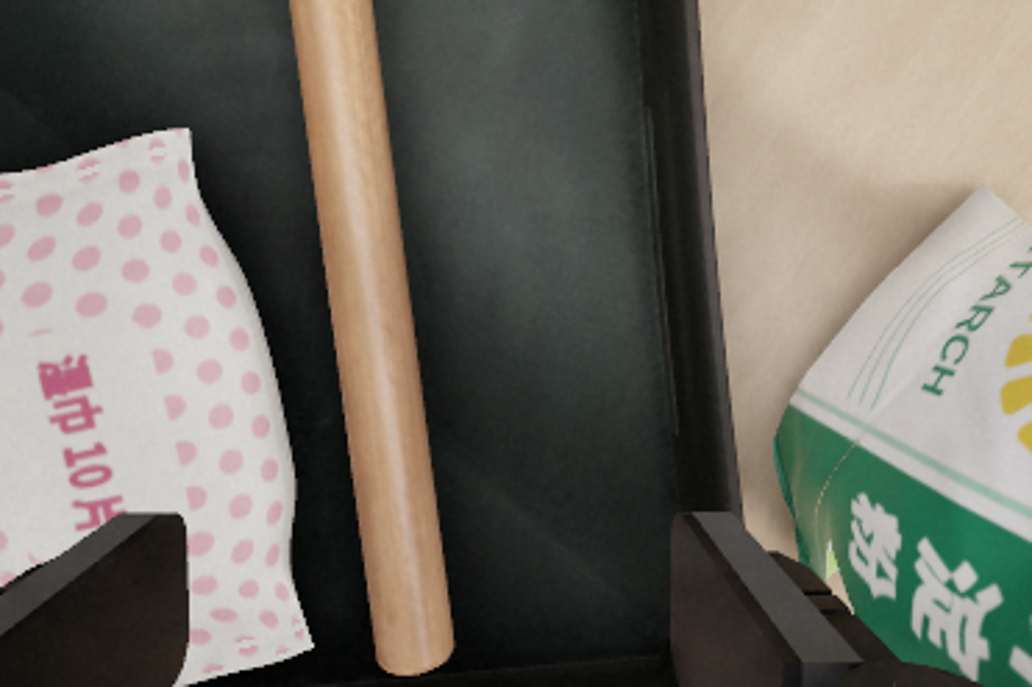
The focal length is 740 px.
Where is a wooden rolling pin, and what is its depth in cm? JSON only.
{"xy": [332, 101], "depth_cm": 21.8}
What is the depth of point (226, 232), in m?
0.248
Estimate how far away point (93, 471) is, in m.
0.226
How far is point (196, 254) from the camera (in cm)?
22.6
